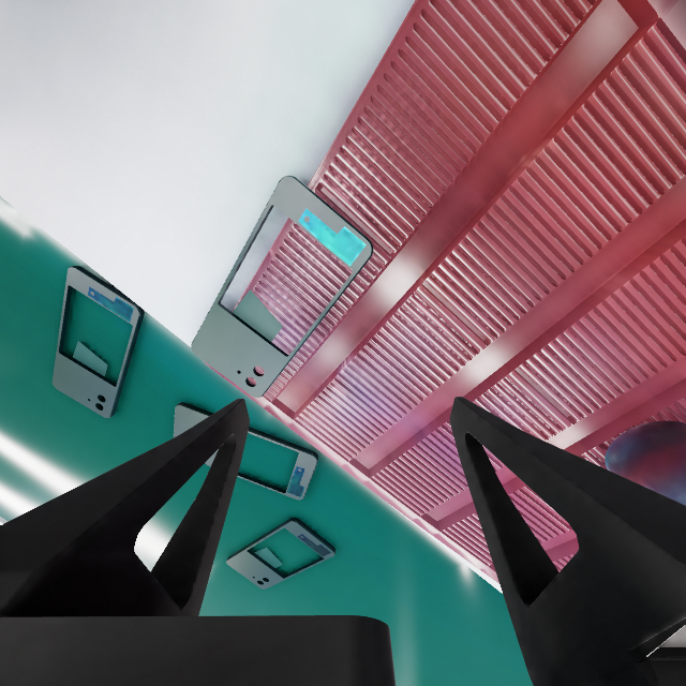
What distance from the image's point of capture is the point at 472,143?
148mm

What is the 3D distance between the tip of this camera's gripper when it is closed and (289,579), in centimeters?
41.2

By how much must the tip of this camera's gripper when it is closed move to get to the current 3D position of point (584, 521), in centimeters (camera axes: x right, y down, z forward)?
(4.7, 0.8, -6.2)

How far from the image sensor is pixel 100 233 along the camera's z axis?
224 millimetres

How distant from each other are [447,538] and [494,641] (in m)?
0.237

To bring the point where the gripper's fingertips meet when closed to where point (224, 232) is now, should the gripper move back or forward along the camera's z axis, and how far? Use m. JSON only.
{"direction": "forward", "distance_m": 0.089}

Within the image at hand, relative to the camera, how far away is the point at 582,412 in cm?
19.5

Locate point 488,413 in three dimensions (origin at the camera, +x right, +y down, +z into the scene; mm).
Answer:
(51, 25, 94)

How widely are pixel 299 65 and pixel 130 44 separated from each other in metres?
0.113

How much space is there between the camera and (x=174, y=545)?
3.31 inches

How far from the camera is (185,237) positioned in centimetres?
21.3

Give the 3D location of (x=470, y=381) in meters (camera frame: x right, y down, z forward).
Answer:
(0.100, 0.030, 0.210)

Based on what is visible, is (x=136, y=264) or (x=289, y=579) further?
(x=289, y=579)

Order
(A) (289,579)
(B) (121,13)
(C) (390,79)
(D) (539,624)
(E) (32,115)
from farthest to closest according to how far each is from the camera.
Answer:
1. (A) (289,579)
2. (E) (32,115)
3. (B) (121,13)
4. (C) (390,79)
5. (D) (539,624)

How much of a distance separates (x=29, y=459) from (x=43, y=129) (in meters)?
0.429

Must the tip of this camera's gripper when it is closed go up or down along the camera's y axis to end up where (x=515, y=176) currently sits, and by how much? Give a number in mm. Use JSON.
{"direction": "up", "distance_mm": 124}

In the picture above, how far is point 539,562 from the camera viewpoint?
0.265 feet

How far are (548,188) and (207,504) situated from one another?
0.732ft

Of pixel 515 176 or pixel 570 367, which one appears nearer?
pixel 515 176

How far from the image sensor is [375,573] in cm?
34.2

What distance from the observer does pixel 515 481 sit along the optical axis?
235 mm

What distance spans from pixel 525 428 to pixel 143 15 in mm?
384

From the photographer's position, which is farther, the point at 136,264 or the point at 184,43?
the point at 136,264

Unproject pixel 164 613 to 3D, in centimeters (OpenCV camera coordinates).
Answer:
(-4.4, 6.7, 6.6)

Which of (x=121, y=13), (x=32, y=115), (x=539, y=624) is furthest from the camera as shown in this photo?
(x=32, y=115)

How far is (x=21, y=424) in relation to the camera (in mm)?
351

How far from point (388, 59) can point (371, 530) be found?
40.5 cm
